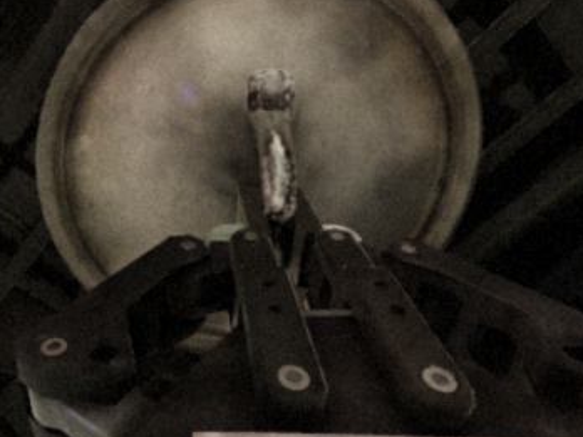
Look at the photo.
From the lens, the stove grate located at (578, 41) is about 24 cm away.
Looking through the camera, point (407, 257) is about 13 cm away.
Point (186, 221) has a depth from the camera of 19 cm.
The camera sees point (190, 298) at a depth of 12 cm.
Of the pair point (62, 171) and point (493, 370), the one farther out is point (62, 171).
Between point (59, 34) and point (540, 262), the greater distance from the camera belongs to point (540, 262).
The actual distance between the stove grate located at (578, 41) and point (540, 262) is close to 12 cm.
